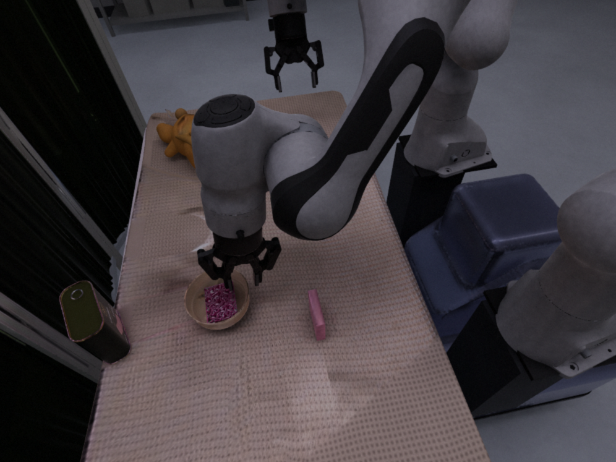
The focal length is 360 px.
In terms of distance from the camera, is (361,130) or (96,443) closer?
(361,130)

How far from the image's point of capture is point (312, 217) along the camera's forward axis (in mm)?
393

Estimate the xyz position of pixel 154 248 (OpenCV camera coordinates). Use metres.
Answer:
(-0.342, 0.040, 0.818)

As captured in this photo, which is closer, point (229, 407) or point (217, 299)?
point (229, 407)

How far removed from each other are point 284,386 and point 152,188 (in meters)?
0.611

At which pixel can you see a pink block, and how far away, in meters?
(319, 325), 0.616 meters

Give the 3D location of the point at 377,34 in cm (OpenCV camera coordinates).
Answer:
(6.4, -18.1, 33.5)

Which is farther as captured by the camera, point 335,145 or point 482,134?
point 482,134

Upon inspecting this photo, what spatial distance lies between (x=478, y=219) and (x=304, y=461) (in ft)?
1.922

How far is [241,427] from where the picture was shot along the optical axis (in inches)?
22.96

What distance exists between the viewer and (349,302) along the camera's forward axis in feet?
2.336

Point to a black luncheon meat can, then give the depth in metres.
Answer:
(81,326), 0.587 metres

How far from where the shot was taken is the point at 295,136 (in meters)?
0.436

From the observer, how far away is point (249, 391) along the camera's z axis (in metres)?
0.617

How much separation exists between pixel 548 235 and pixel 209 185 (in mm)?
702

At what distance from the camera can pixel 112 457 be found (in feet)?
1.857

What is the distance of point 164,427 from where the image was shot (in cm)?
58.9

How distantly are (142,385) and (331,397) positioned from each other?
32.6 cm

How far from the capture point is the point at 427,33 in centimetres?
32.1
